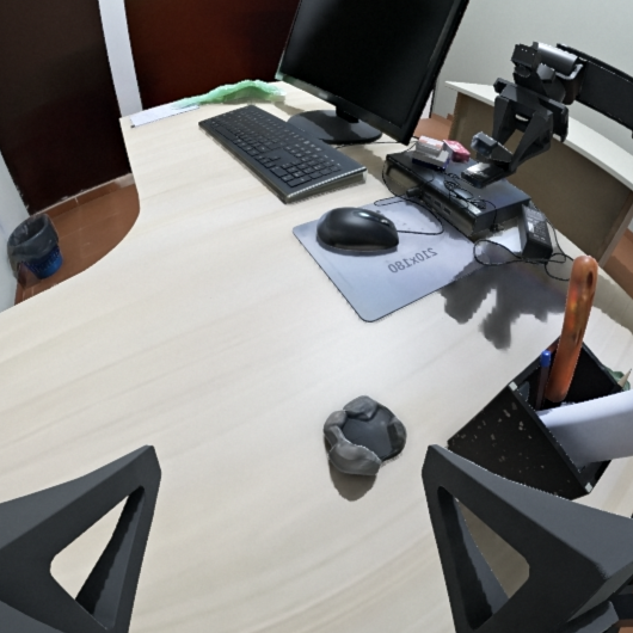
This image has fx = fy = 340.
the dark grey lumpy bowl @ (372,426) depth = 26.7 cm
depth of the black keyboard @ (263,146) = 56.6 cm
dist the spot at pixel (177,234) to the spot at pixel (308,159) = 25.5 cm
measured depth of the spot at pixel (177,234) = 42.1 cm
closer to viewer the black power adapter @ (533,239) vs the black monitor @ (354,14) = the black power adapter
